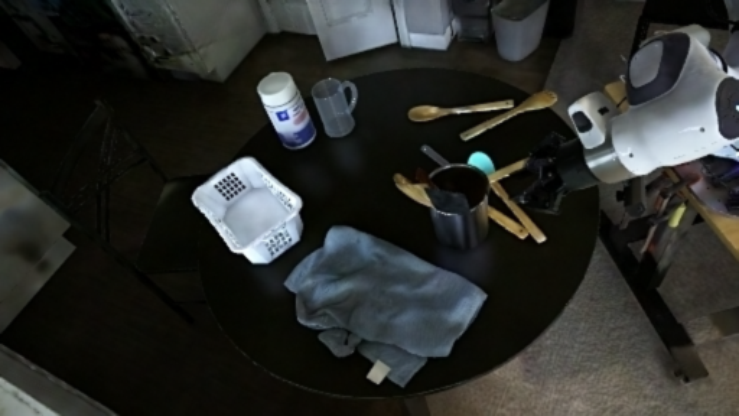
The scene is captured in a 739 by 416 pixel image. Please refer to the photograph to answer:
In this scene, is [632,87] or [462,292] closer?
[632,87]

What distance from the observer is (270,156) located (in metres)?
1.498

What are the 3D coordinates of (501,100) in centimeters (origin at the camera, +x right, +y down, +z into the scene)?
(38.5, -31.4, 142.8)

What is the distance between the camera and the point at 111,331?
216.4 cm

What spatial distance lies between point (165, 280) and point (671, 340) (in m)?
2.042

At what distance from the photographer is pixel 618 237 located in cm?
181.3

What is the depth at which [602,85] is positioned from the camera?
95.07 inches

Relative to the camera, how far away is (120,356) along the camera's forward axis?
81.82 inches

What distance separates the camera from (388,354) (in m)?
1.037

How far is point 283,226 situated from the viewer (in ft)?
3.842

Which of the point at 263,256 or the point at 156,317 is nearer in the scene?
the point at 263,256

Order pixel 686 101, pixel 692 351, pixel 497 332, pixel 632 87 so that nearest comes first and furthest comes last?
pixel 686 101, pixel 632 87, pixel 497 332, pixel 692 351

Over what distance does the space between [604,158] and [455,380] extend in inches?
21.32

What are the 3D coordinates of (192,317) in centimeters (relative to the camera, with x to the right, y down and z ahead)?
(-76.5, 47.2, 211.8)

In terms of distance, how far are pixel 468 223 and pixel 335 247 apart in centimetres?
34.7

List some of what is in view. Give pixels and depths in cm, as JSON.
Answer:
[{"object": "spoon", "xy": [539, 237], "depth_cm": 110.1}, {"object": "clear mug", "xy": [328, 110], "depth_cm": 140.0}, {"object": "blue gray cloth", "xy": [363, 283], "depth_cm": 112.6}, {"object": "container", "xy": [514, 29], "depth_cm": 251.4}, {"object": "black spatula", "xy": [435, 197], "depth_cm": 95.2}, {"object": "black chair", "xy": [184, 218], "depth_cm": 183.2}]

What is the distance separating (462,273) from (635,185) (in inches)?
18.68

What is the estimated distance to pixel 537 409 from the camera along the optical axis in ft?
5.271
